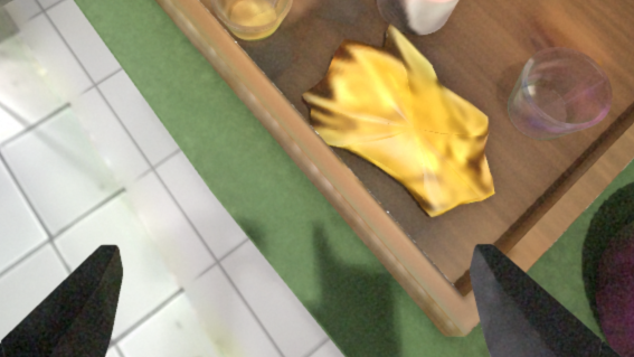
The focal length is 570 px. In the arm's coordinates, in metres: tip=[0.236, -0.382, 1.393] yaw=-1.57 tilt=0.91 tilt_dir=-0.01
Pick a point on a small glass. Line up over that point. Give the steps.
Small glass: at (554, 92)
Spot straight below the gripper: (275, 328)
Offset right in the picture ≈ 0.215 m
Offset up in the picture ≈ 0.159 m
Picture right, in the arm's axes = (cos(yaw), sin(yaw)) = (cos(-1.57), sin(-1.57)) = (0.001, -1.000)
Picture up, in the arm's axes = (-sin(yaw), cos(yaw)) = (1.000, 0.001)
Move = offset right × picture right + offset up × picture up = 0.215 × (0.001, -1.000) + 0.159 × (1.000, 0.001) = (0.159, -0.215) m
New position = tip + move = (0.236, -0.382) + (0.159, -0.215) = (0.395, -0.597) m
Distance to move = √(0.159² + (-0.215)²) = 0.267 m
Lined up to begin with (within 0.02 m)? 0.267 ≥ 0.02, so no
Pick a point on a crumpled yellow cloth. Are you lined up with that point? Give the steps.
Crumpled yellow cloth: at (418, 138)
Spot straight below the gripper: (275, 328)
Offset right in the picture ≈ 0.099 m
Offset up in the picture ≈ 0.115 m
Picture right, in the arm's axes = (cos(yaw), sin(yaw)) = (cos(-1.57), sin(-1.57)) = (0.001, -1.000)
Picture up, in the arm's axes = (-sin(yaw), cos(yaw)) = (1.000, 0.001)
Move = offset right × picture right + offset up × picture up = 0.099 × (0.001, -1.000) + 0.115 × (1.000, 0.001) = (0.115, -0.099) m
New position = tip + move = (0.236, -0.382) + (0.115, -0.099) = (0.351, -0.481) m
Distance to move = √(0.115² + (-0.099)²) = 0.152 m
Lined up (within 0.02 m)? 0.152 ≥ 0.02, so no
